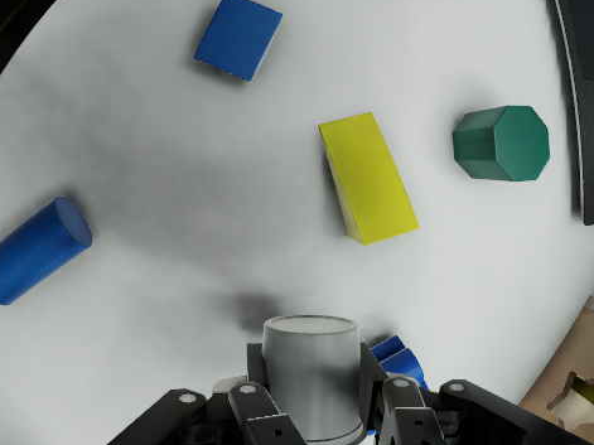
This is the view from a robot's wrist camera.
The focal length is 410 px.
need width of the yellow wedge block at pixel 358,170 0.032 m
the yellow wedge block at pixel 358,170 or the blue small block at pixel 236,20 nearer to camera the blue small block
Please report the distance between the lens and the green octagonal block at pixel 492,153. 0.169 m
In this picture, how far from the camera is the blue cylinder block at pixel 63,219? 0.169 m
